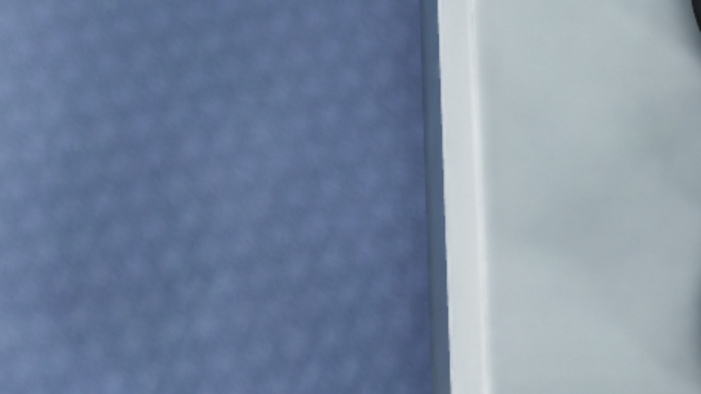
Q: Does the TCP fall short of point (100,74) after 14 centimeters along its heading?
A: No
Q: I'm aiming for point (100,74): left or right from here? Tell me briefly.
A: I'd say left.
